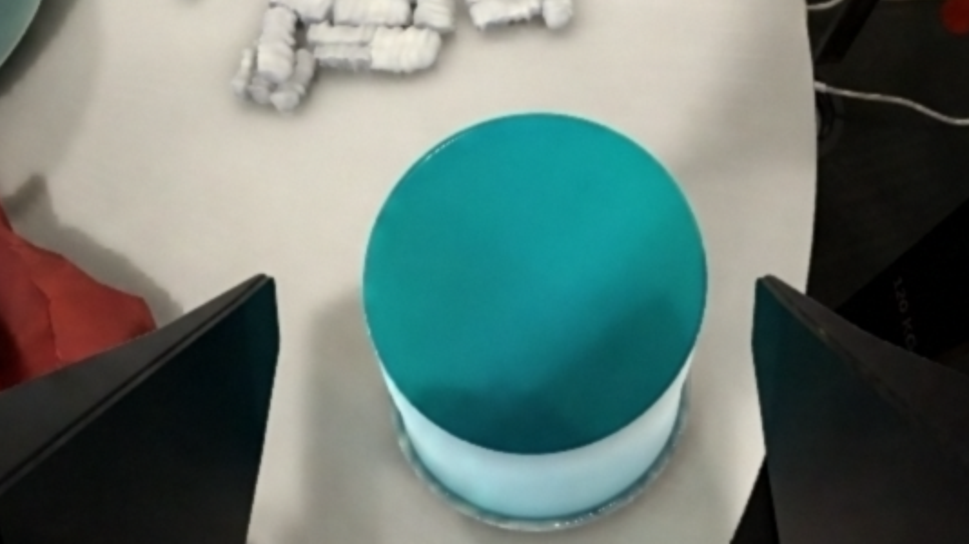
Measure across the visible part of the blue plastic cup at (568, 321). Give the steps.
True size: about 5.8 cm
Opposite edges: (366, 321), (702, 321)
Size in pixels = 702 - 366 = 336 px
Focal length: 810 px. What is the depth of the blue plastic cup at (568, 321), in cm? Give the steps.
Distance = focal length * true size / size in pixels = 810 * 5.8 / 336 = 14.0 cm
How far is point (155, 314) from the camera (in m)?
0.259
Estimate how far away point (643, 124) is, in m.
0.284
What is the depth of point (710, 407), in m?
0.247
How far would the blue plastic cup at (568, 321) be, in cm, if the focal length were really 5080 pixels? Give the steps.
Distance = focal length * true size / size in pixels = 5080 * 5.8 / 336 = 87.7 cm
